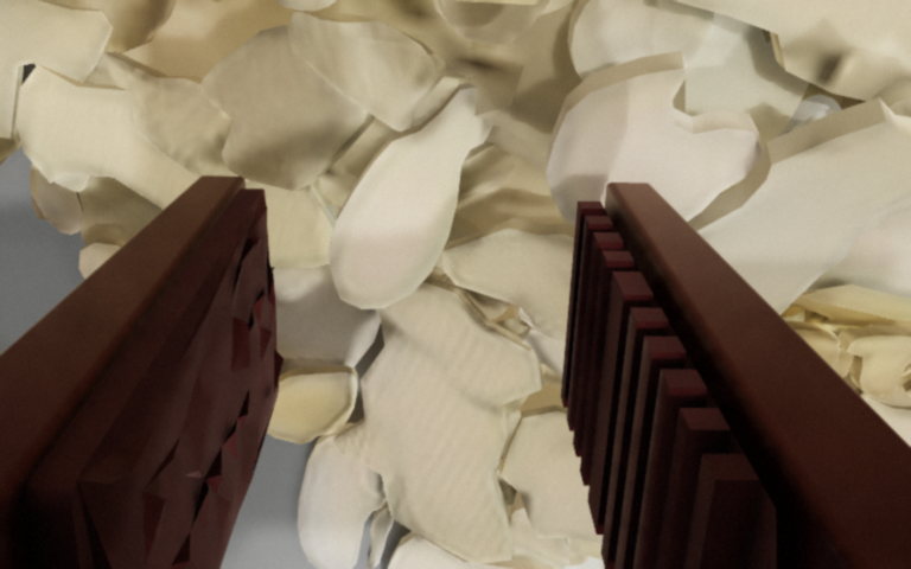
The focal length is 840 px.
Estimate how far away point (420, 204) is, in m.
0.12
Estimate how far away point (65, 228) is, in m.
0.15
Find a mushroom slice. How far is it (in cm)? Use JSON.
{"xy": [409, 231], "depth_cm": 11.7}
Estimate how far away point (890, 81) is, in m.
0.09
